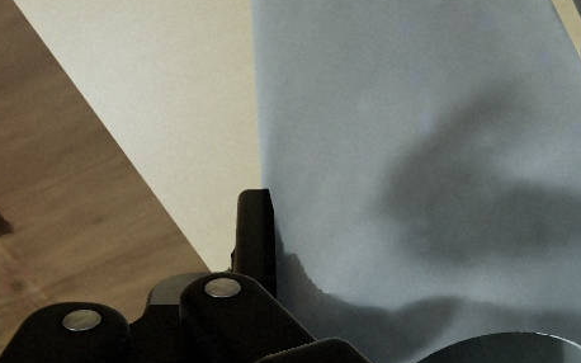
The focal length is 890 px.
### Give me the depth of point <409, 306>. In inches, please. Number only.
4.7

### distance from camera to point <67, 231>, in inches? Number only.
58.6

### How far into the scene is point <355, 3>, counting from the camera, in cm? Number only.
15.9

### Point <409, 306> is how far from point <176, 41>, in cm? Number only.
33.1

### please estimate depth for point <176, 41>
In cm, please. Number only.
43.2

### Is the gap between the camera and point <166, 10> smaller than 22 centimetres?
No

